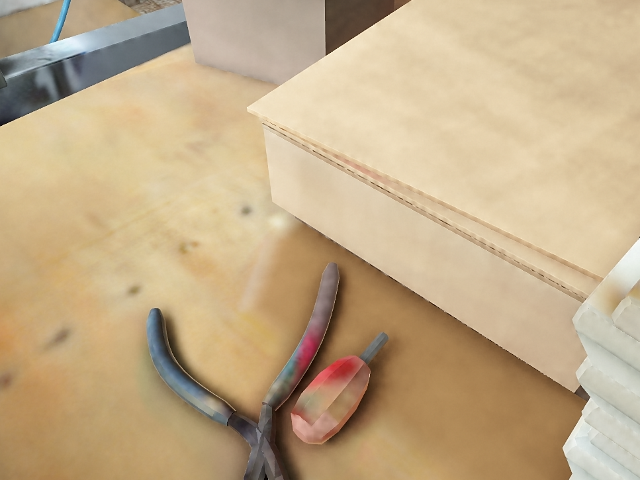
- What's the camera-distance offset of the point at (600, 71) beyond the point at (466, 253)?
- 7.0 cm.
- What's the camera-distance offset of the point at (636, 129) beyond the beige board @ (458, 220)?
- 3.8 cm.
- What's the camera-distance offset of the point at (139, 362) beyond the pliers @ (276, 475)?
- 5.0 cm.
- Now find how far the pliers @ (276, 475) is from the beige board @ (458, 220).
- 14.0 cm.
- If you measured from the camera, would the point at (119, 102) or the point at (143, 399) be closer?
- The point at (143, 399).
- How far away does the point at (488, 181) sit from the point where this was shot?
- 24.1 cm.
